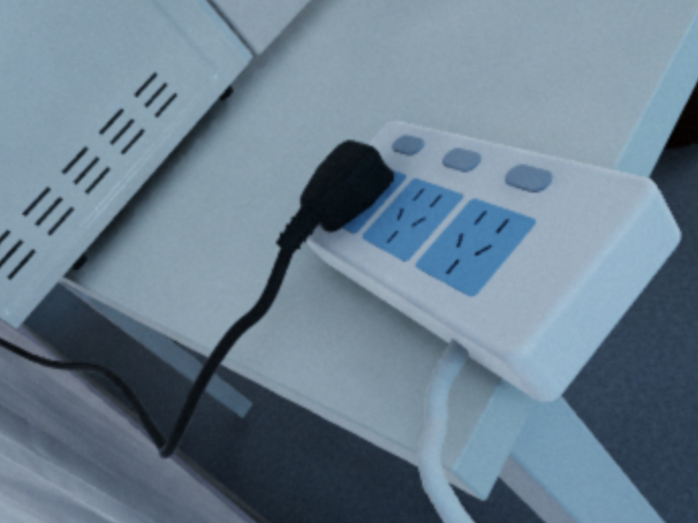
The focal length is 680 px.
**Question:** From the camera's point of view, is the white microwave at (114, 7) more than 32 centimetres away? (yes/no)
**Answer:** yes

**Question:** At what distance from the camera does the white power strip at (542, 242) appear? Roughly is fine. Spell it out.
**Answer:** twenty-four centimetres

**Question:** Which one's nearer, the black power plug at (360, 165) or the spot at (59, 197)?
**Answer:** the black power plug at (360, 165)

